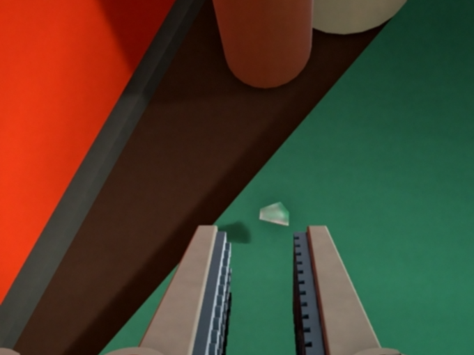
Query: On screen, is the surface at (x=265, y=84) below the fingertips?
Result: No.
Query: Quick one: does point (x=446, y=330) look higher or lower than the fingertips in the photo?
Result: In the photo, point (x=446, y=330) appears lower than the fingertips.
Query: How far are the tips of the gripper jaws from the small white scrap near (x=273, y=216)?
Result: It measures 3.3 inches.
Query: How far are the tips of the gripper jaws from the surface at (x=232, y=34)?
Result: It measures 5.0 inches.
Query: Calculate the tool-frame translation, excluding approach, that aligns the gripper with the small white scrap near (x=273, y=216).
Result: Move the gripper 0.1 inches right and 0.7 inches down.
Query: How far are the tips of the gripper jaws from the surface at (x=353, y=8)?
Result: It measures 6.2 inches.
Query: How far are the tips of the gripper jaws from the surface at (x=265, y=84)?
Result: It measures 5.8 inches.
